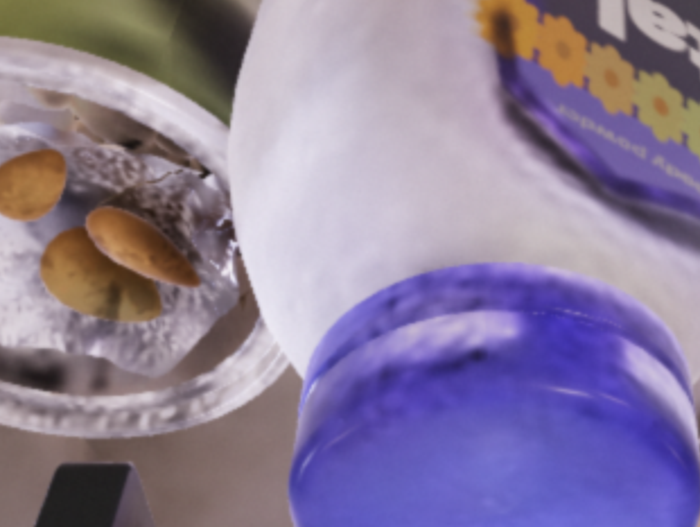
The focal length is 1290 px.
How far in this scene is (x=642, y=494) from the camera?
0.12 meters

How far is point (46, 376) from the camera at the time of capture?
9.84 inches

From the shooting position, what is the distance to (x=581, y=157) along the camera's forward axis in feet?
0.44

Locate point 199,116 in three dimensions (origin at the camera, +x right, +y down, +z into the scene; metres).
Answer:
(-0.021, -0.021, 0.193)

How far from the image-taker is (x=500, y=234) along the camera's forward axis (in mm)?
128

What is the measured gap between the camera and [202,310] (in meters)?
0.24

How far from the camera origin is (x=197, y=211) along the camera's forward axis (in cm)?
22.5

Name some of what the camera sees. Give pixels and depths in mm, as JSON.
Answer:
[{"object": "almond", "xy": [125, 247], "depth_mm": 219}]

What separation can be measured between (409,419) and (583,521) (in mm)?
22

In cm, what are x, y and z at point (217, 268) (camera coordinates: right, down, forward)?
(-2.2, 0.1, 22.7)

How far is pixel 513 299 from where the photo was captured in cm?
12.0

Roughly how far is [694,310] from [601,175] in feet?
0.06

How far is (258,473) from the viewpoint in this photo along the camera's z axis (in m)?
0.35

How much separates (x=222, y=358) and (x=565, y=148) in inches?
4.69

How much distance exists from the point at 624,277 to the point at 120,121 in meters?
0.12
